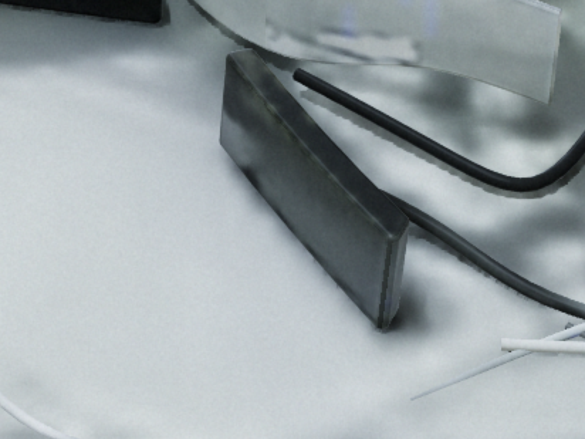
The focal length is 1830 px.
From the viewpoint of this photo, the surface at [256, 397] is 63.0 cm away.
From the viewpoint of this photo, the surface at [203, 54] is 79.5 cm away.
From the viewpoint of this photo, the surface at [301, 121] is 68.4 cm away.
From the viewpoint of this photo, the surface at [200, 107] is 76.3 cm away.
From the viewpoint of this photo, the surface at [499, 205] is 72.1 cm away.
